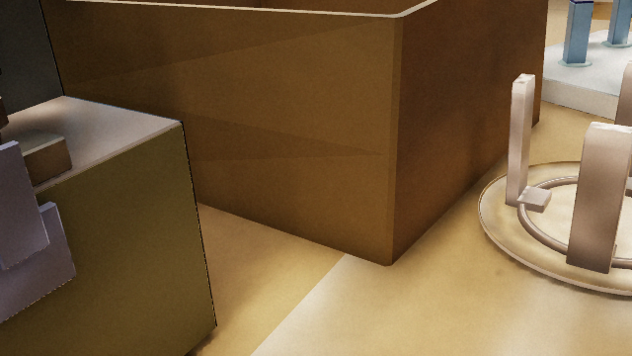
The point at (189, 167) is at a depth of 17.9 cm.
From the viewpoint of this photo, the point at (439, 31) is 21.1 cm away.
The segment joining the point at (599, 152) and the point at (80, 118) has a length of 17.1 cm.
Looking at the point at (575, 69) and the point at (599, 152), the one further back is the point at (575, 69).
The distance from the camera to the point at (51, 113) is 18.5 cm.
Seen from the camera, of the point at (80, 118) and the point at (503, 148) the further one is the point at (503, 148).
